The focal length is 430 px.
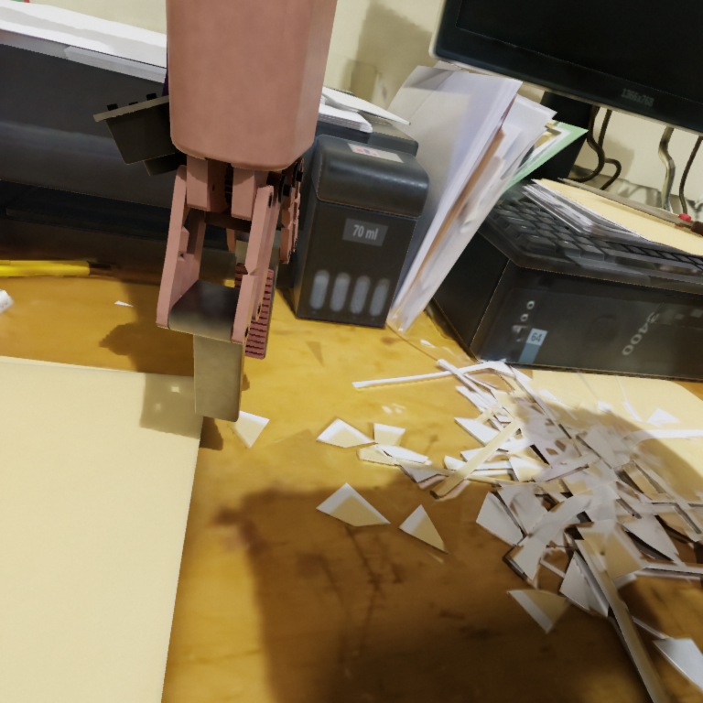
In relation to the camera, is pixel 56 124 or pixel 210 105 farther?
pixel 56 124

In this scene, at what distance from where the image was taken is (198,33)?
117mm

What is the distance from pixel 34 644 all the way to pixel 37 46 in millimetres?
390

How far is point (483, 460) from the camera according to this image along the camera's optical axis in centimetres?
27.6

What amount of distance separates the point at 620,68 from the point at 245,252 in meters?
0.47

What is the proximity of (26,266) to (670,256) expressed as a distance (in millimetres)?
546

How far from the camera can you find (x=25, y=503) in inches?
7.20

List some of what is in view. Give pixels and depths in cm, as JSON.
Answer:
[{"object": "paper offcut", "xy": [247, 424], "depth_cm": 26.2}]

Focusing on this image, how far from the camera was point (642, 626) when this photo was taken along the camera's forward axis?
0.693 ft

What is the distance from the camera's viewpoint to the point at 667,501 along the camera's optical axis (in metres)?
0.28

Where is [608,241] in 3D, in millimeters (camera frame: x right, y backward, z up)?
(226, -381, 97)

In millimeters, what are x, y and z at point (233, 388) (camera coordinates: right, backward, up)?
(-54, -197, -17)

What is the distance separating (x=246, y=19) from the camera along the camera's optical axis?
115mm

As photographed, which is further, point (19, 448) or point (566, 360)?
point (566, 360)

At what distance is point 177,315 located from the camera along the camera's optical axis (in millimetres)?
153

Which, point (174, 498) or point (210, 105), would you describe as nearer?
point (210, 105)

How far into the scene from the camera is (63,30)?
0.835 ft

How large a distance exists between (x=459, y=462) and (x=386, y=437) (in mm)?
48
